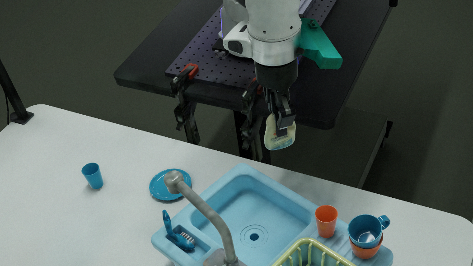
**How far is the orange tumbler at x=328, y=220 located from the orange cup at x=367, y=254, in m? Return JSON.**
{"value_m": 0.106}

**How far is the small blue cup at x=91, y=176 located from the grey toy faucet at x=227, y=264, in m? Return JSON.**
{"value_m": 0.481}

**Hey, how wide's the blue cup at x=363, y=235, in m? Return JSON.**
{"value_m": 0.058}

